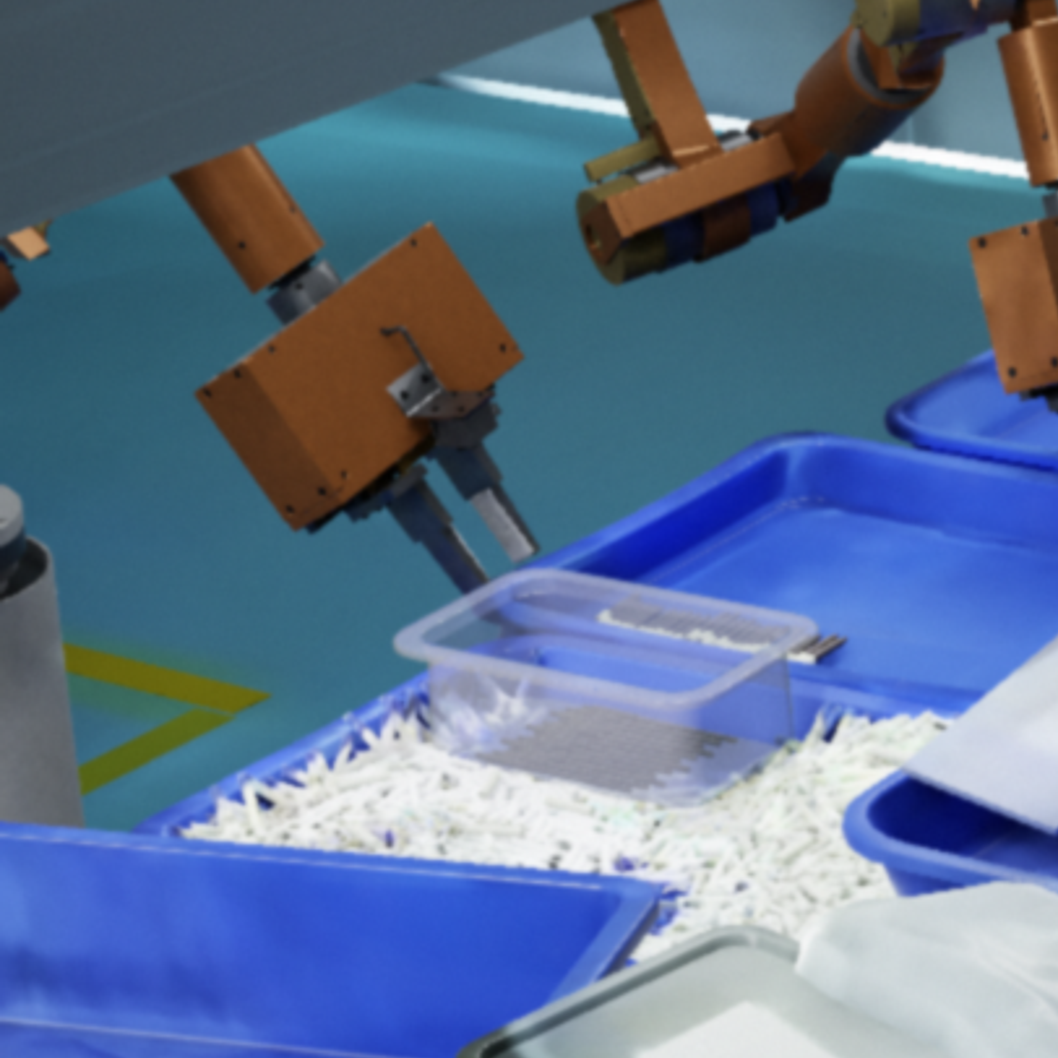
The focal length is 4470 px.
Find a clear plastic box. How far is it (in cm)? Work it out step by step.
Pixel: (673, 759)
Edges: (393, 647), (791, 722)
Size in pixels = sqrt((791 - 393)^2 + (722 - 647)^2) = 405 px
Actual size ≈ 19.0 cm
Distance = focal length * actual size / size in pixels = 4470 * 19.0 / 405 = 209.7 cm
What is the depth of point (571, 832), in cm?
203.9
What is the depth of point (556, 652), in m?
2.188
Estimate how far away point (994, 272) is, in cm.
228.9
